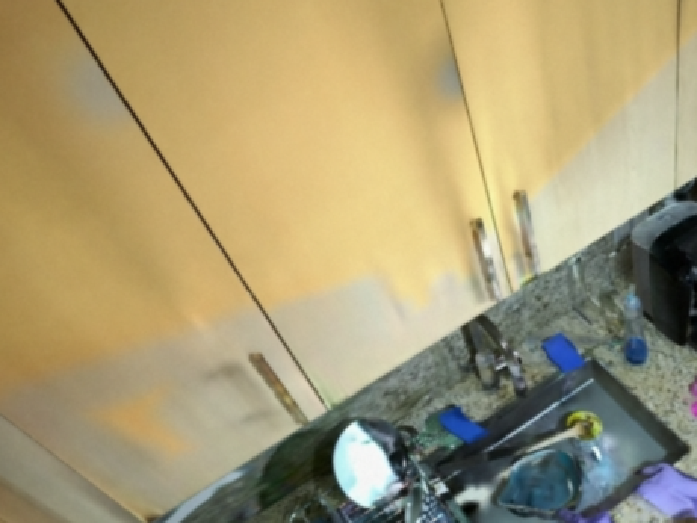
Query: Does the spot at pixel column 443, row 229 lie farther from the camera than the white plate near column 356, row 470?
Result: no
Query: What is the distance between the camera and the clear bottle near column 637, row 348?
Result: 176.5 cm
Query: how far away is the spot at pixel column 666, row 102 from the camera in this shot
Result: 124.2 cm
